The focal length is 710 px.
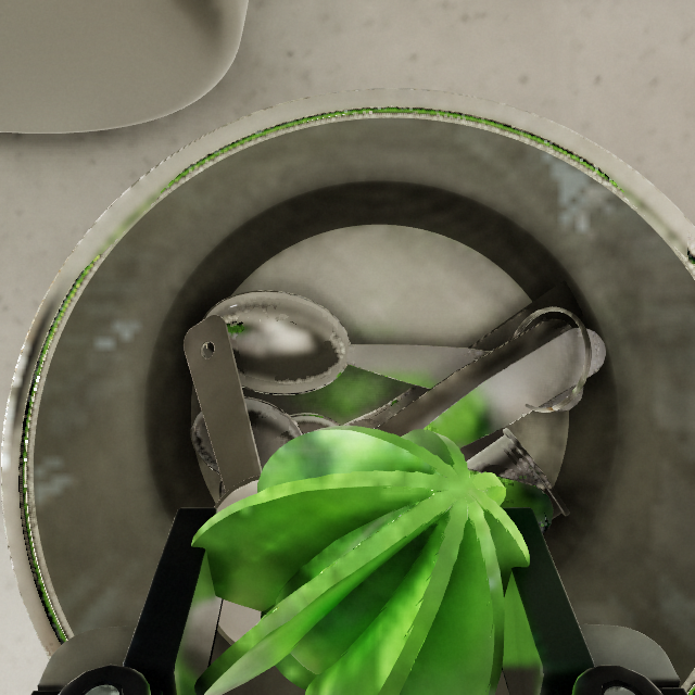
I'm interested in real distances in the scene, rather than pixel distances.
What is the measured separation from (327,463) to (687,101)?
21.1 cm

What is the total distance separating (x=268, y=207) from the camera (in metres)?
0.239

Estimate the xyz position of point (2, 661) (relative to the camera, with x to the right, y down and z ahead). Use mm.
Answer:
(-129, 118, 268)

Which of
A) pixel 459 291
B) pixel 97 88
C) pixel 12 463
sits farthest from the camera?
pixel 459 291

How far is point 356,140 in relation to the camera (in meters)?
0.176

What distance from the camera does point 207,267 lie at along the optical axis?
246 millimetres

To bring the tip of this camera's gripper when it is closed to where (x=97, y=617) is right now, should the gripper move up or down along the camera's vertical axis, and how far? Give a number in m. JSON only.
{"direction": "down", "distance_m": 0.029}

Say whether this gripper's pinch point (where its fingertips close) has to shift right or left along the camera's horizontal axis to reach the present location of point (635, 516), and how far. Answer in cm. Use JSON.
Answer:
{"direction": "right", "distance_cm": 8.6}

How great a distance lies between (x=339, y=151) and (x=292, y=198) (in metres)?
0.056

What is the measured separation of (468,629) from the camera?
4.21 inches

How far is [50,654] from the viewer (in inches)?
6.21

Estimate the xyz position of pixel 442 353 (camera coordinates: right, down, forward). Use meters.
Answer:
(0.032, 0.002, 0.237)

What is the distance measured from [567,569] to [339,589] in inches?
6.46

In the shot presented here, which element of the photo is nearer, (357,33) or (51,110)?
(51,110)

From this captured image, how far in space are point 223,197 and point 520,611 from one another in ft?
0.421

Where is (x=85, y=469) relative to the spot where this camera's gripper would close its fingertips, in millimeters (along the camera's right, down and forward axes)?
(-71, -4, 53)

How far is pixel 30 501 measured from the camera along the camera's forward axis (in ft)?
0.520

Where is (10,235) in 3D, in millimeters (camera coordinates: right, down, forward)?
(-122, -41, 259)

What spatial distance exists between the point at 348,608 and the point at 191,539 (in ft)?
0.096

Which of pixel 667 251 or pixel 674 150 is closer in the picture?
pixel 667 251

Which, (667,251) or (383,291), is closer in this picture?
(667,251)

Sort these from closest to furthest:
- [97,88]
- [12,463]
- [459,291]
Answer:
[12,463] < [97,88] < [459,291]

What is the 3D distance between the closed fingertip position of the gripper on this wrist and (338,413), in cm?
11.7

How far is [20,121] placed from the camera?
22.9 cm

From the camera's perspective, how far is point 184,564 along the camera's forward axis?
0.375 feet

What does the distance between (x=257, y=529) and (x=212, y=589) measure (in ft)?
0.068

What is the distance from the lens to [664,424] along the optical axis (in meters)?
0.205
